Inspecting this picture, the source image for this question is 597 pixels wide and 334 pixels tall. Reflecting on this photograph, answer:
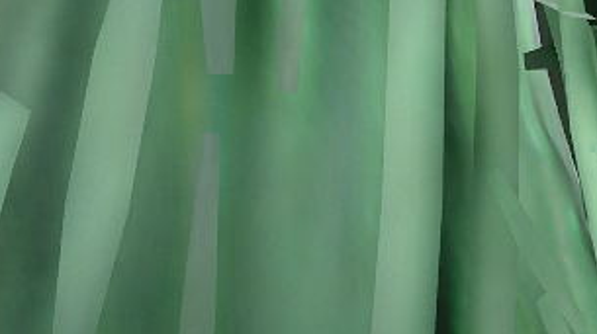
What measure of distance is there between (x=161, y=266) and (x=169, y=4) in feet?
0.072

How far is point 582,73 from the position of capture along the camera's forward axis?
0.289 feet

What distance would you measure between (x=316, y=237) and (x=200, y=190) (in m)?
0.012

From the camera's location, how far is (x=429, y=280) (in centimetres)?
6.1

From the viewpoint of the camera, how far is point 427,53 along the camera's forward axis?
0.223 ft

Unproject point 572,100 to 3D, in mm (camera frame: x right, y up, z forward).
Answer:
(32, 8, 87)

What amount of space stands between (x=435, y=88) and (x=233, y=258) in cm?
2.4

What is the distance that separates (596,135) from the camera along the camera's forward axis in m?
0.088

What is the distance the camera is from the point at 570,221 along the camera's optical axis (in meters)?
0.093

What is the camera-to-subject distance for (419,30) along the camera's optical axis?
0.069m

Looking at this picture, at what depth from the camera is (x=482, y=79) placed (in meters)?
0.079

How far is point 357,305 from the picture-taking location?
64 mm

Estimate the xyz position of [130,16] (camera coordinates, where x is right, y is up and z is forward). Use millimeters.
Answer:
(-14, 12, 58)

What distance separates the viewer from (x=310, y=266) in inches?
2.46

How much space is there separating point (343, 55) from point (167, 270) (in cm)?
2.6

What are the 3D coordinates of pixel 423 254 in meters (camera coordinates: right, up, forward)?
(0.011, -0.008, 0.062)
